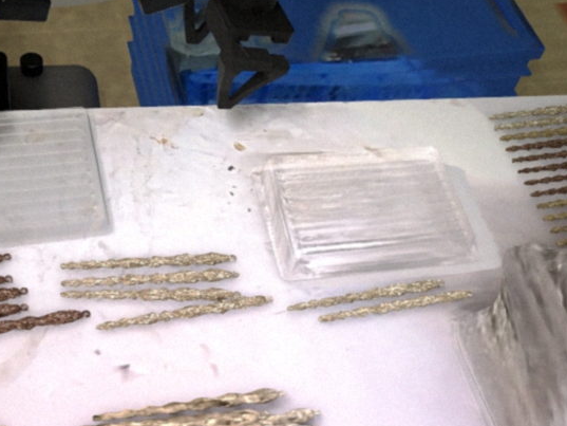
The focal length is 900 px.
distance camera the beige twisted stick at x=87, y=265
810 mm
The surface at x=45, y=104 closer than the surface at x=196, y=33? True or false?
false
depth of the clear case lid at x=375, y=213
882 mm
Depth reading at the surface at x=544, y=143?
1003 mm
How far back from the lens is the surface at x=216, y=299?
813 mm
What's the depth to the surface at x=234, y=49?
789 mm
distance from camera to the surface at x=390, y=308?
836 mm
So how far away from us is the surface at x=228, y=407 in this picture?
726 mm
